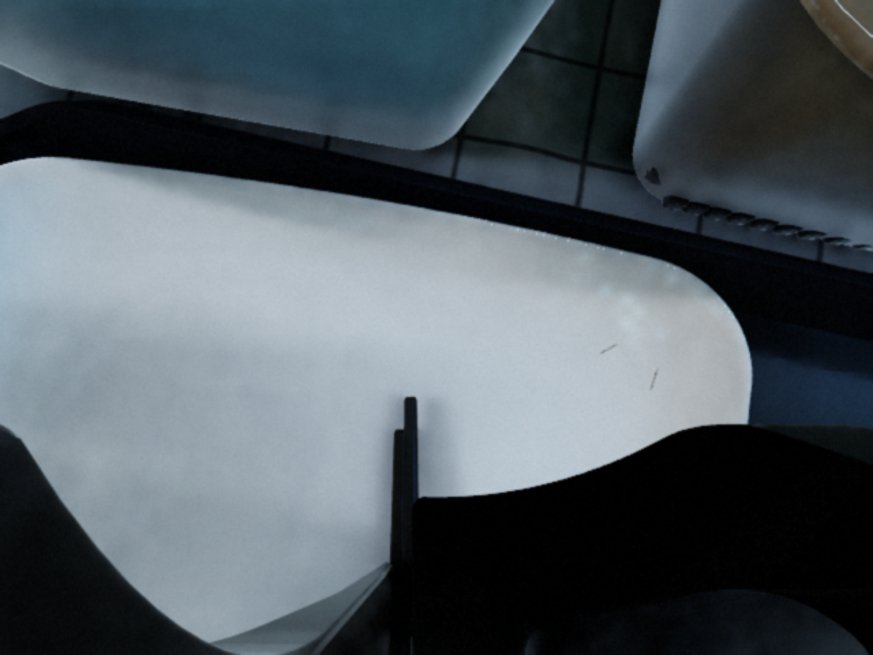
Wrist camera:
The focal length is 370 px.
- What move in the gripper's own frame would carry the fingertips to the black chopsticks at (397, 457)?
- 0.2 centimetres to the left; 3.2 centimetres up; 1.2 centimetres forward
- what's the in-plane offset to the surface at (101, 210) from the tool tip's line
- 8.9 centimetres to the left; 10.1 centimetres up
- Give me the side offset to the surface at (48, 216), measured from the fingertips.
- 10.2 centimetres to the left
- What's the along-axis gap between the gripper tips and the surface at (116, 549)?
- 0.6 centimetres
